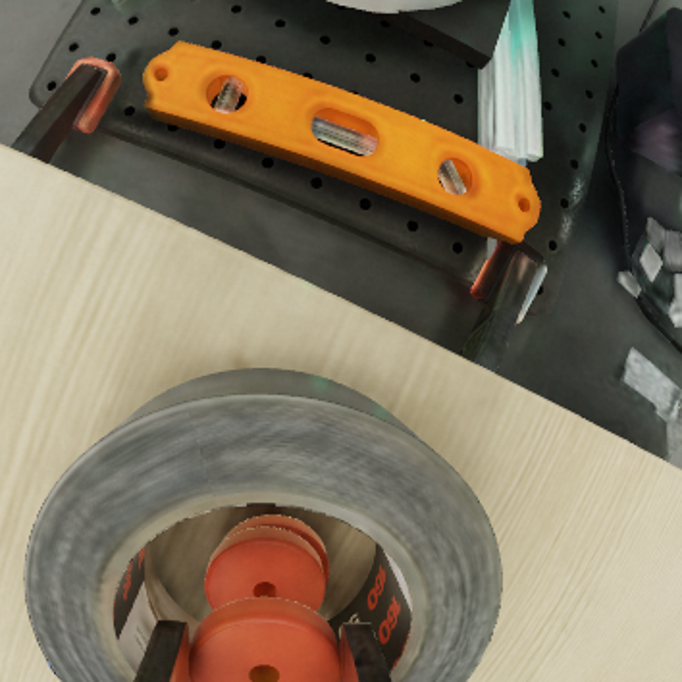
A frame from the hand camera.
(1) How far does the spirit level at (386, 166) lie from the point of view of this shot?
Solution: 21.1 cm
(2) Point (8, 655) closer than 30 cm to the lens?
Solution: Yes
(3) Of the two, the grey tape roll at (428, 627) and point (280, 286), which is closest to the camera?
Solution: The grey tape roll at (428, 627)
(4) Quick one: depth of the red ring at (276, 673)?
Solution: 10.2 cm
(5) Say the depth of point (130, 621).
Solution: 11.4 cm
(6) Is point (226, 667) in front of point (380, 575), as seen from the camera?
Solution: Yes
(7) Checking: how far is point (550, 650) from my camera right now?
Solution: 17.8 cm
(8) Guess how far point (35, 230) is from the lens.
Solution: 13.7 cm
